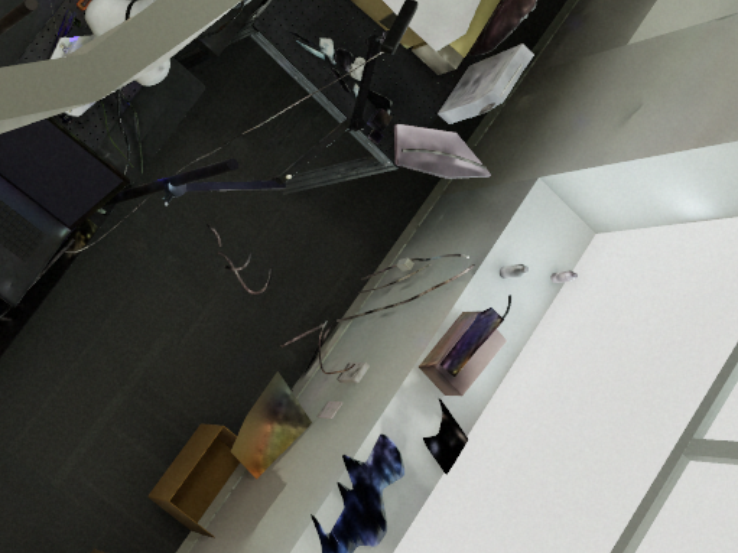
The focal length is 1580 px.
Find the distance between pixel [358, 480] and the camera. Measure in feet.
=> 15.2
What's the distance from my viewpoint to pixel [205, 376] (feet)?
=> 17.2
Pixel [107, 98] closer than 7.5 feet to the lens?
=> nope
From where this photo was taken, how far away is pixel [618, 35] (feet)?
=> 17.5
Find the depth of pixel [189, 405]. Measure in feet.
=> 17.1
Calculate the distance from pixel [358, 480] to pixel [558, 185]. Measure in feet.
=> 3.8
